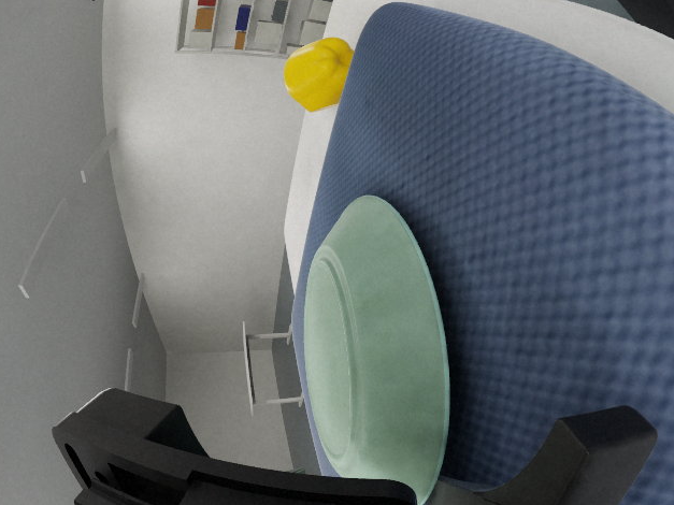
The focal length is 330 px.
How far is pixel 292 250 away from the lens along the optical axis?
0.713 meters

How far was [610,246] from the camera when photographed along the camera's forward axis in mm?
57

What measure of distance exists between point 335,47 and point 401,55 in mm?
193

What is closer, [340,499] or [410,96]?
[340,499]

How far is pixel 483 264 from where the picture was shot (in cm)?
10.2

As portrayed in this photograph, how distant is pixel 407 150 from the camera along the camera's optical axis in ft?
0.490

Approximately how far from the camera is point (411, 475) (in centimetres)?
10.9

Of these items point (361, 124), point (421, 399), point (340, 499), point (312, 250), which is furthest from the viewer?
point (312, 250)

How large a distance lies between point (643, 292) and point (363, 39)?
0.234 m

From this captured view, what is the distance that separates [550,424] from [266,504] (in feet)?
0.265

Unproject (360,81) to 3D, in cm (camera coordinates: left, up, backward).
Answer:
(-1.5, 12.1, -20.8)

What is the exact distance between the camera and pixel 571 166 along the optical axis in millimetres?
68

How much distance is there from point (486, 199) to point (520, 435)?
0.257 ft

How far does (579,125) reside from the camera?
0.065m

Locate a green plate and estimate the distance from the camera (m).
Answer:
(369, 259), 0.142 m

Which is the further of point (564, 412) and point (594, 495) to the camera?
point (564, 412)

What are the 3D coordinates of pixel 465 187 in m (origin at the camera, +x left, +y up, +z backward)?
(-0.046, 0.024, -0.110)

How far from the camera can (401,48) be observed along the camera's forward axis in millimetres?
154
